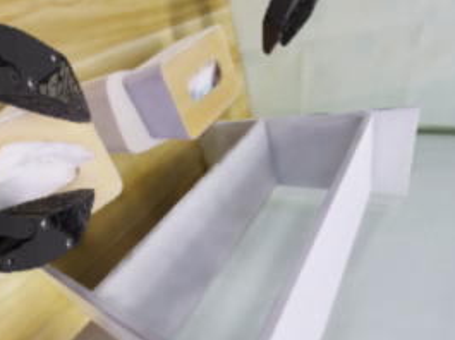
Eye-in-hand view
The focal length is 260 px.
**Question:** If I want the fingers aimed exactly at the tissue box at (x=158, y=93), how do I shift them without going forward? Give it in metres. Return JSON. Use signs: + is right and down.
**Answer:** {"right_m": 0.023, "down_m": -0.076}

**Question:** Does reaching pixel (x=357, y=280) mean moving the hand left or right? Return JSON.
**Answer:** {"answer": "right"}

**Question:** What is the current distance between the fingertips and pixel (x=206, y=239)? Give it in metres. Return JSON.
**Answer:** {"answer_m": 0.242}

